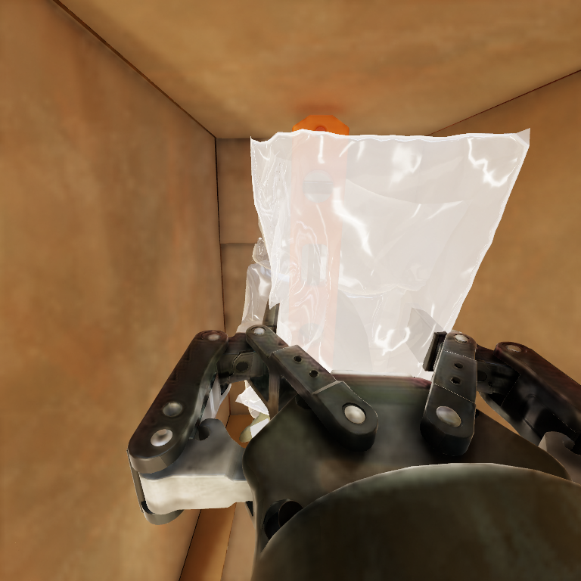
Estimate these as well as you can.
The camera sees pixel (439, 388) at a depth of 0.08 m.
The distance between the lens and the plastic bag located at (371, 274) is 0.12 m.
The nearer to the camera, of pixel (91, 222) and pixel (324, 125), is pixel (91, 222).
